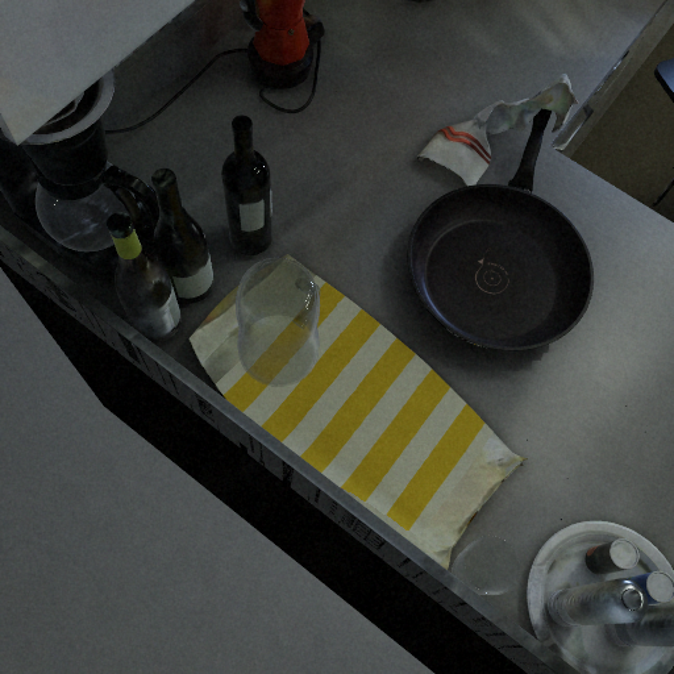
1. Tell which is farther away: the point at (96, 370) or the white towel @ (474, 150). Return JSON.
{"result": "point at (96, 370)"}
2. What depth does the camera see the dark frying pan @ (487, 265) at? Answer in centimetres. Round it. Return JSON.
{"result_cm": 125}
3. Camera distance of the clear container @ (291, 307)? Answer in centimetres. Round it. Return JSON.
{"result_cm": 95}
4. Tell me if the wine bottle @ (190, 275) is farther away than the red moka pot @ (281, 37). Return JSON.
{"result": false}
